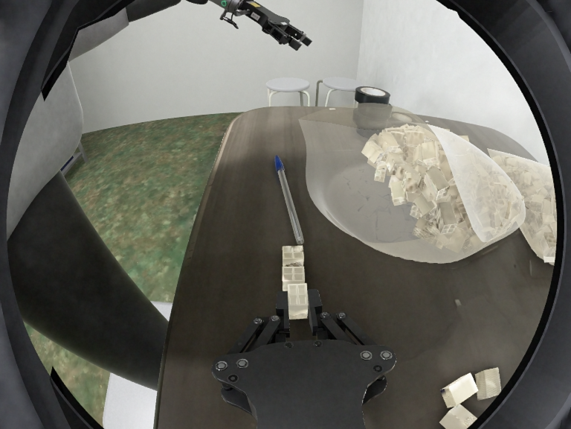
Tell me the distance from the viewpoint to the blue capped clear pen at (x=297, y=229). Somewhere near 25 cm.
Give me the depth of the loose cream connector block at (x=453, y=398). The camera is 13 cm from the loose cream connector block at (x=453, y=398).
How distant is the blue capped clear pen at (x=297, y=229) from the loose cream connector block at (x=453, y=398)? Around 21 cm.
